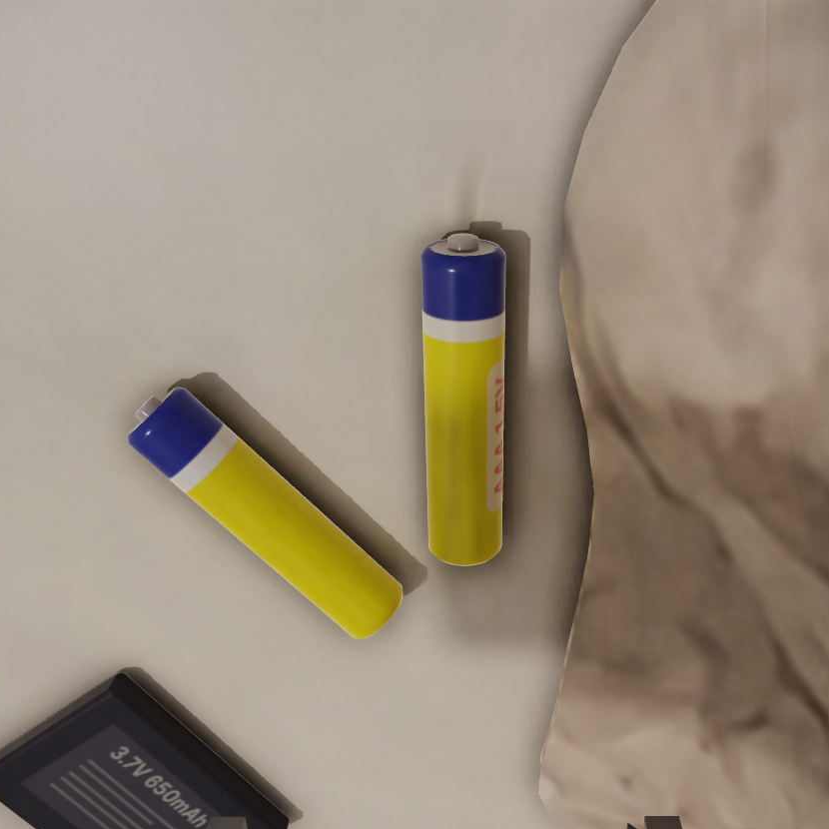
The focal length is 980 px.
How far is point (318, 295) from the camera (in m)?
0.127
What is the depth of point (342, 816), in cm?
17.1
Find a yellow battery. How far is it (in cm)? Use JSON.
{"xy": [476, 470], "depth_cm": 12.7}
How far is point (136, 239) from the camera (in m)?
0.124
